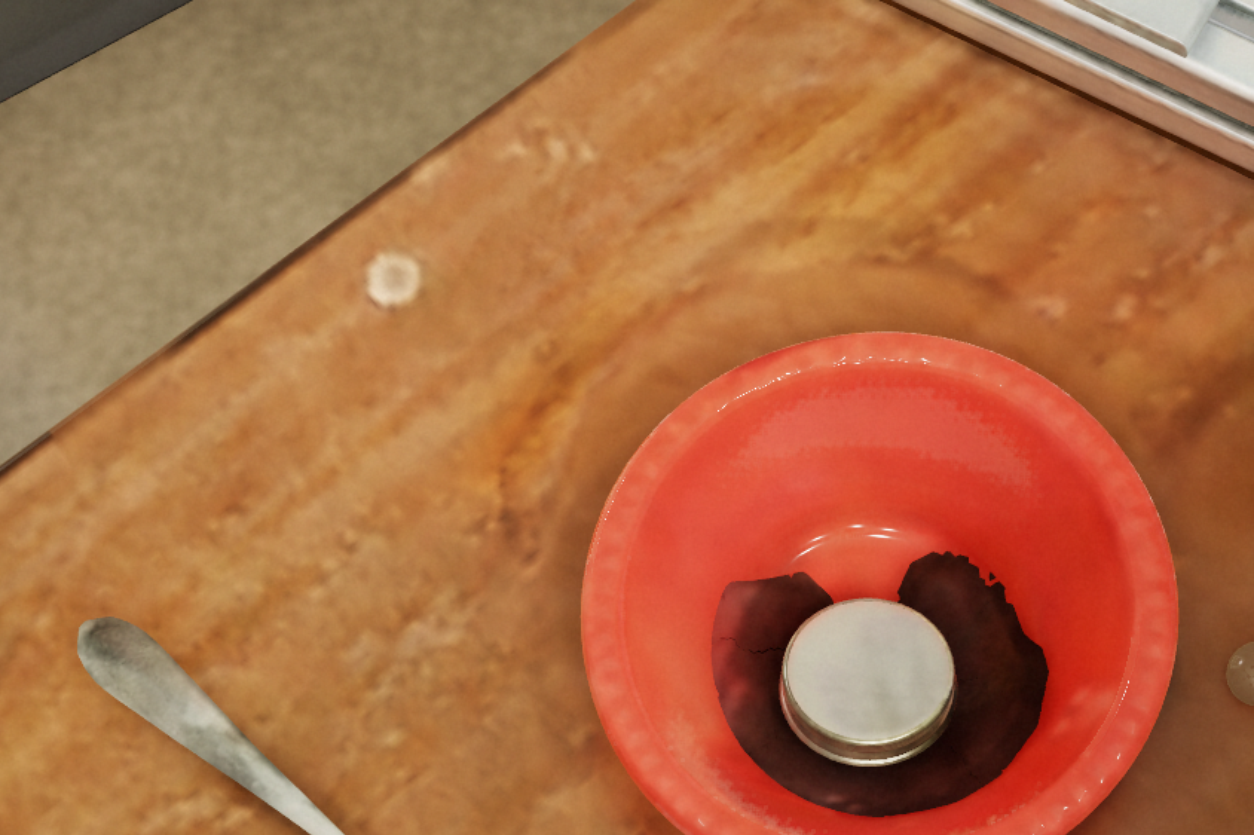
### How far apart are the silver spoon at 130,676 and the silver jar lid at 877,650 in real space, point to point? A rough figure will do.
20 cm

### I need the width of the silver jar lid at 877,650. A rough figure will do.
4 cm

### The silver jar lid at 877,650 is how far from the camera? A rough figure will do.
76 cm

